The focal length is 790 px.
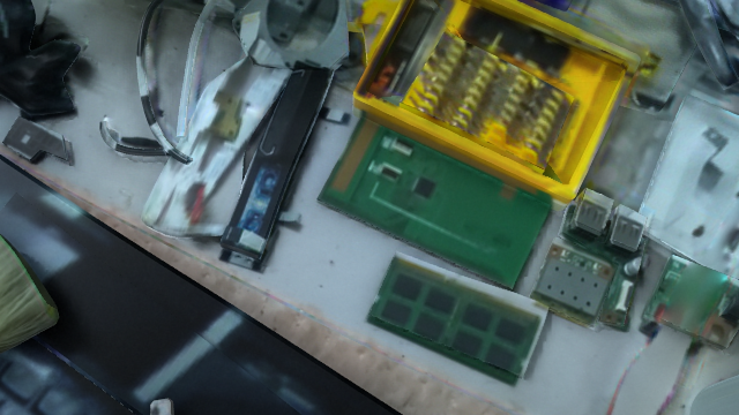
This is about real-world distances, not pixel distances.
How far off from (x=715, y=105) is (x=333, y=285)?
0.648ft

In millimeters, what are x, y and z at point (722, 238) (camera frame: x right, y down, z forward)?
(156, 14, 352)

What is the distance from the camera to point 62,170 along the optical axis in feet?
1.147

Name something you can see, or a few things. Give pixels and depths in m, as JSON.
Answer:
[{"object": "green ram stick", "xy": [425, 303], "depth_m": 0.337}, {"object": "yellow bit case", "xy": [509, 76], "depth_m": 0.359}, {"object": "green circuit board", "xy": [422, 196], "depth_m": 0.351}, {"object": "black bar", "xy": [293, 129], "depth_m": 0.353}, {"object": "white ribbon cables", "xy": [183, 206], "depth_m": 0.341}, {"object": "usb port board", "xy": [582, 216], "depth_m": 0.341}]

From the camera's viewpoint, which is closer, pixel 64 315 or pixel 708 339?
pixel 64 315

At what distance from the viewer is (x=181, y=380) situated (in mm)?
298

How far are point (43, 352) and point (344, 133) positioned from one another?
0.156 meters

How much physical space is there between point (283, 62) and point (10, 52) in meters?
0.120

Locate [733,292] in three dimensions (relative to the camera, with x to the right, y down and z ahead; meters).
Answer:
(0.158, 0.037, 0.344)

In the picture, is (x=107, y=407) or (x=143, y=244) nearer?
(x=107, y=407)

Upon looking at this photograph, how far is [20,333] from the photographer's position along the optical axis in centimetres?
28.5

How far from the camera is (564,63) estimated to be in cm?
36.9

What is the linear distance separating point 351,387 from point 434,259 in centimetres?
7.2

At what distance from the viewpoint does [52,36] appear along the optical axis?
0.369 metres

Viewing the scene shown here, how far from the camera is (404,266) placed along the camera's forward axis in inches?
13.42

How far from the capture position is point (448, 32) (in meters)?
0.365

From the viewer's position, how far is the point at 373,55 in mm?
355
